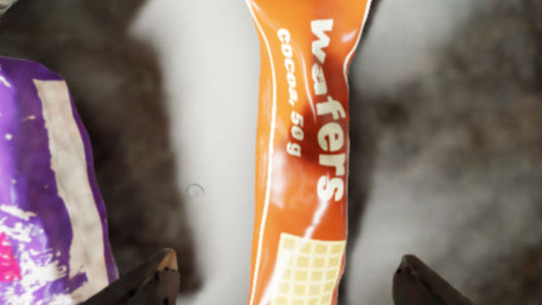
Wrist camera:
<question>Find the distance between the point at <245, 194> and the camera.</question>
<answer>Around 6.2 in.</answer>
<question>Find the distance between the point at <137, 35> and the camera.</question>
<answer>Around 5.4 in.</answer>
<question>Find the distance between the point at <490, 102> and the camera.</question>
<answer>Around 5.6 in.</answer>
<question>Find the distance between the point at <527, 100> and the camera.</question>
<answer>Around 5.6 in.</answer>
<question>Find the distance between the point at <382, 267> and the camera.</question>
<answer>Around 6.6 in.</answer>
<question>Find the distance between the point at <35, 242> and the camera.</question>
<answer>Around 4.1 in.</answer>
